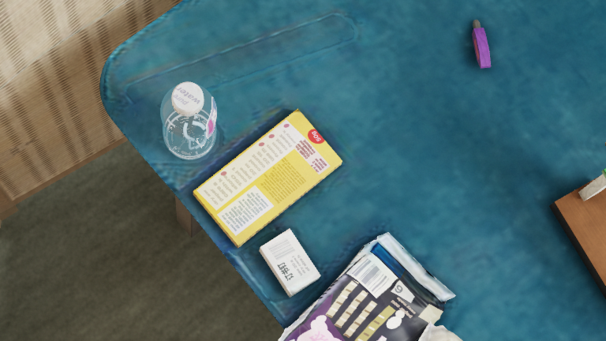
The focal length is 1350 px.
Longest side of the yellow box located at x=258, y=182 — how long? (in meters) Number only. 0.15
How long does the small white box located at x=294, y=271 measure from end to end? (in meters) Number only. 0.06
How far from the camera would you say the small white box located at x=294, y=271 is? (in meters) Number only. 1.48
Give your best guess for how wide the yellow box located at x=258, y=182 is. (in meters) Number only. 0.08
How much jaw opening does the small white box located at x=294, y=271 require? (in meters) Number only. 0.04
